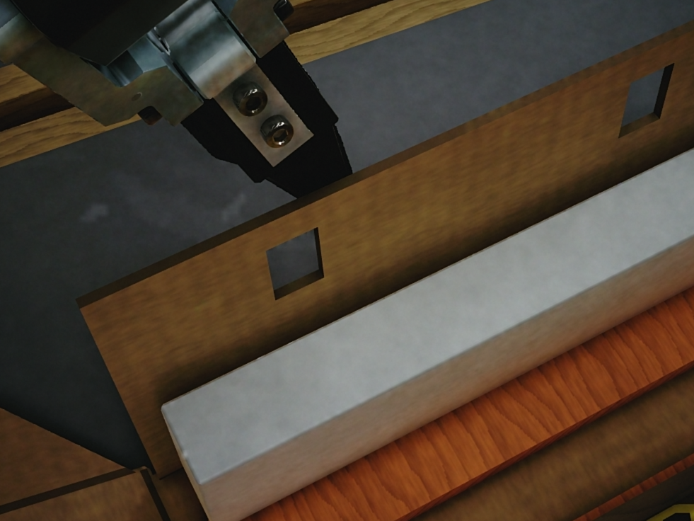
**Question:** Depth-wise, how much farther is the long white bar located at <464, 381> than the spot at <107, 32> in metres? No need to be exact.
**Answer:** 0.13

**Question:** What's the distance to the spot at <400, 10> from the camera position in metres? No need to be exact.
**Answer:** 0.35

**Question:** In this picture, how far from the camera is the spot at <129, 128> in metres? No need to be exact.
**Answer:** 0.33

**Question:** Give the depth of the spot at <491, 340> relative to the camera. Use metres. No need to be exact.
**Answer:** 0.25

